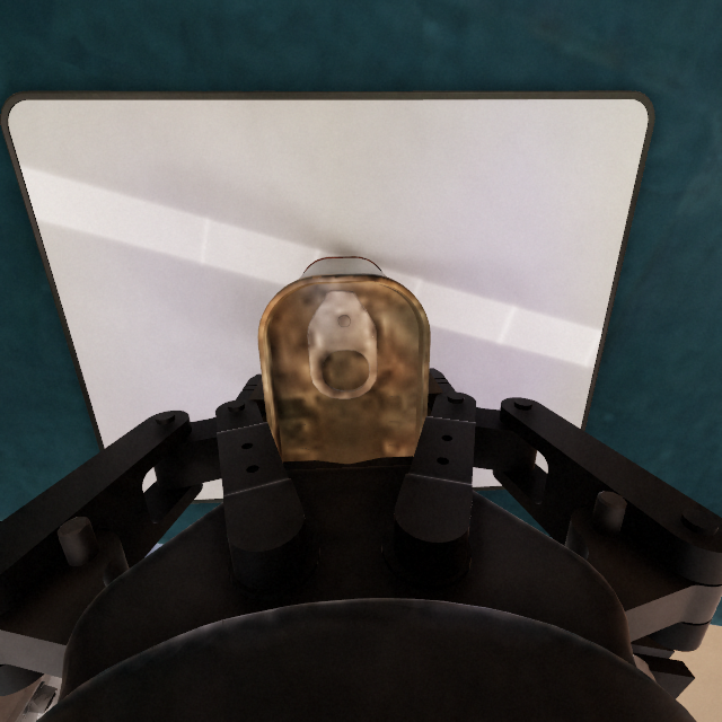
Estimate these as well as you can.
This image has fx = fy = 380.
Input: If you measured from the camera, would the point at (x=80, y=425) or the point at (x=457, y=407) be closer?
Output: The point at (x=457, y=407) is closer.
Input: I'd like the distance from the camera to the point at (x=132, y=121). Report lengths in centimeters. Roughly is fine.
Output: Close to 17 centimetres.
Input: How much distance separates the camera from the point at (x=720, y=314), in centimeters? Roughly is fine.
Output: 23 centimetres or so.
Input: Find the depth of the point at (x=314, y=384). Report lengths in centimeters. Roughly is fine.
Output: Around 12 centimetres.
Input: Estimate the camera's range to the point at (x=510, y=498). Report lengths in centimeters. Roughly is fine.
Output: Close to 27 centimetres.
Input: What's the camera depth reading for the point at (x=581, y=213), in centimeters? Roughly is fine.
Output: Roughly 20 centimetres from the viewpoint.
